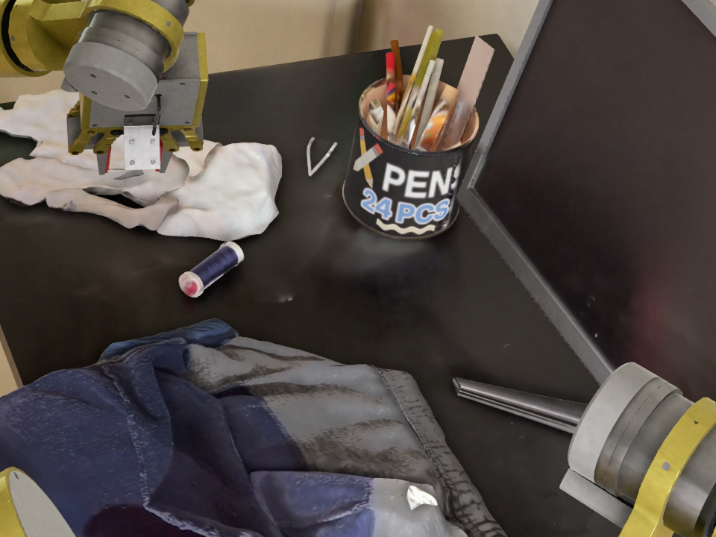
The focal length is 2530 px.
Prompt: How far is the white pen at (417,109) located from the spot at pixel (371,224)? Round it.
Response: 0.1 m

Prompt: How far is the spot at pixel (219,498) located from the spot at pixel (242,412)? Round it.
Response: 0.1 m

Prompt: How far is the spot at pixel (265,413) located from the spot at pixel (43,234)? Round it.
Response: 0.3 m

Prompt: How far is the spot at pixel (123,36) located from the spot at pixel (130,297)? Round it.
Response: 0.4 m

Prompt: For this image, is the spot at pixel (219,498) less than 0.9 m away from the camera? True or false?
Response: False

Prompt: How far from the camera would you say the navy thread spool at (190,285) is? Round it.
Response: 2.0 m

